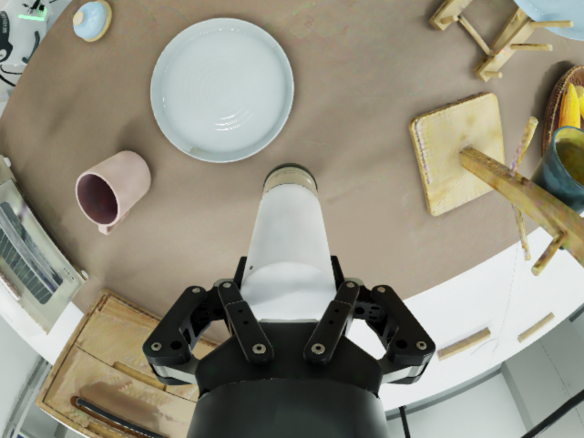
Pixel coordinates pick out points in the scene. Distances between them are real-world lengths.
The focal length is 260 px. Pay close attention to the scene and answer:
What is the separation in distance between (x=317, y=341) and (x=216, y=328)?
505mm

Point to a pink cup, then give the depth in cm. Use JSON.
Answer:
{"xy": [113, 185], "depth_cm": 26.3}

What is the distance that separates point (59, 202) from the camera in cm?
37.8

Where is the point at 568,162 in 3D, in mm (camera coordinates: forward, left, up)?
(176, -324, 60)

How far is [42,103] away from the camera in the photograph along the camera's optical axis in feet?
0.908

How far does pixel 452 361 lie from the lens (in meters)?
0.675

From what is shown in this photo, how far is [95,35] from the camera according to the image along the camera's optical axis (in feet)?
0.750

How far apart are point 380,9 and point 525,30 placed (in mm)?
220

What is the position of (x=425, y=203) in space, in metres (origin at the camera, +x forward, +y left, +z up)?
(0.377, -0.211, 0.023)

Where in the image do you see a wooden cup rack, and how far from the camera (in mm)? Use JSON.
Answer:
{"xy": [464, 154], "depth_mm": 307}

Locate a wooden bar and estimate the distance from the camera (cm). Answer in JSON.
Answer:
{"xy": [447, 351], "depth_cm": 60.0}

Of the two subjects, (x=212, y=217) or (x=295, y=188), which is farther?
(x=212, y=217)

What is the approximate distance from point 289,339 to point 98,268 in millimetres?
549

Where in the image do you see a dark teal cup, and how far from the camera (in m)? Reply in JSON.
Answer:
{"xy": [570, 162], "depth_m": 0.172}

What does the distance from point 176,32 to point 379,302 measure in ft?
1.209

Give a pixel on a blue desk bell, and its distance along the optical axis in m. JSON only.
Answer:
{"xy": [93, 17], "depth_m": 0.200}

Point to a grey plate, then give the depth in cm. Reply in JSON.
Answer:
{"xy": [206, 106], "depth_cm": 30.1}

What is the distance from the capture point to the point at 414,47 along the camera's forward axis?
0.262 metres

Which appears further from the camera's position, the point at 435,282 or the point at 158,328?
the point at 435,282

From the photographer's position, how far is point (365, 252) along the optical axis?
1.393 feet

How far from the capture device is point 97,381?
0.325m

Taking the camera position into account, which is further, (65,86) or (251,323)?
(65,86)

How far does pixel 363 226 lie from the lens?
15.67 inches
